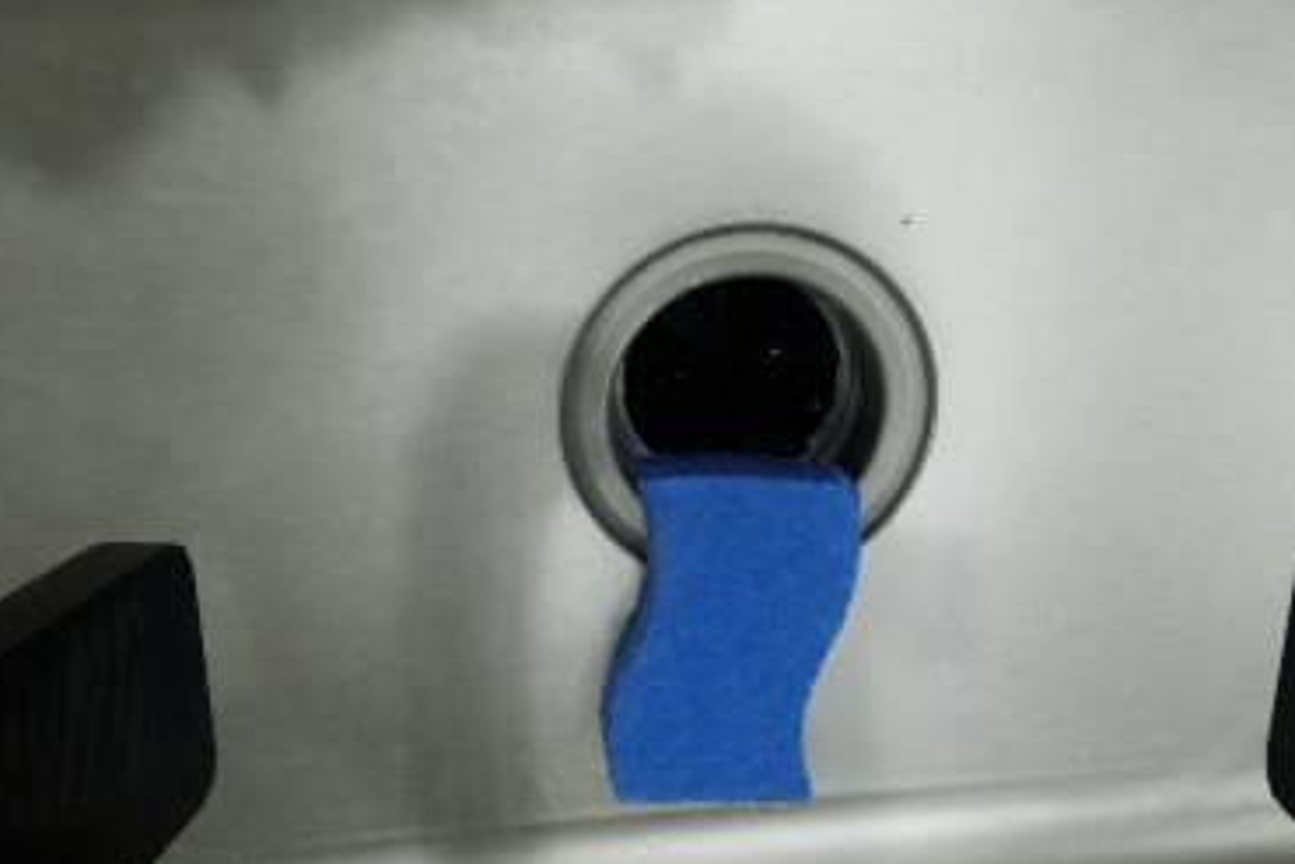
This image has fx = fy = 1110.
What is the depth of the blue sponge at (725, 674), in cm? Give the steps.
Physical span ≈ 11.5 cm
Endpoints: (711, 800), (750, 454)
Span in the image = √((750 - 711)² + (800 - 454)²) = 348 px
Depth = focal length × physical span / span in the image = 1110 × 11.5 / 348 = 36.7 cm
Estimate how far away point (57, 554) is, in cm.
33.7
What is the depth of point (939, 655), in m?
0.39
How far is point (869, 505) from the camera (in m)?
0.37
